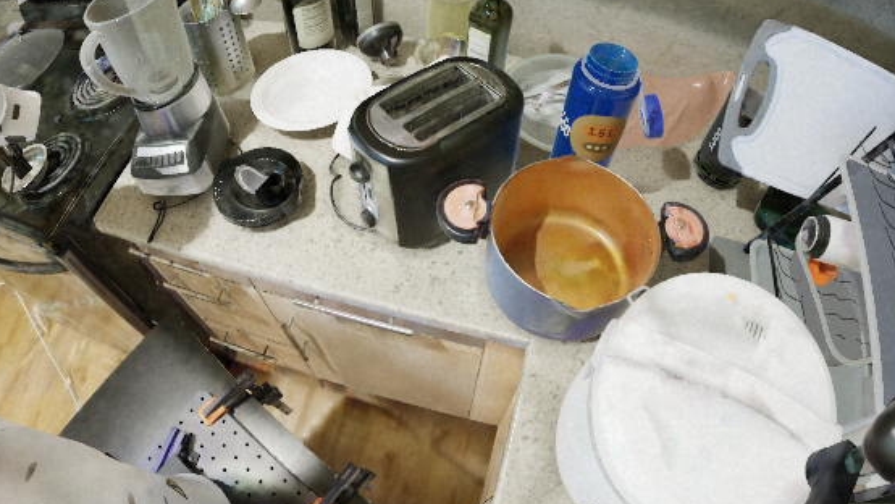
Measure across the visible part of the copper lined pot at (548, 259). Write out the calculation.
Actual size ≈ 24.1 cm
Edges: (488, 287), (626, 180)
Size in the image = √((626 − 488)² + (287 − 180)²) = 175 px
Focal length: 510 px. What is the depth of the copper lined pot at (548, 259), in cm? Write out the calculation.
Distance from the camera = focal length × actual size ÷ size in the image = 510 × 24.1 ÷ 175 = 70.2 cm
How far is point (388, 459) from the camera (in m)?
1.352
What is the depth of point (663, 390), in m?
0.413
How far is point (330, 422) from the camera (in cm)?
138.9
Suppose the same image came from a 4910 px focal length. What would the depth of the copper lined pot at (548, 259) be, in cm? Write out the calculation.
Distance from the camera = focal length × actual size ÷ size in the image = 4910 × 24.1 ÷ 175 = 676.2 cm
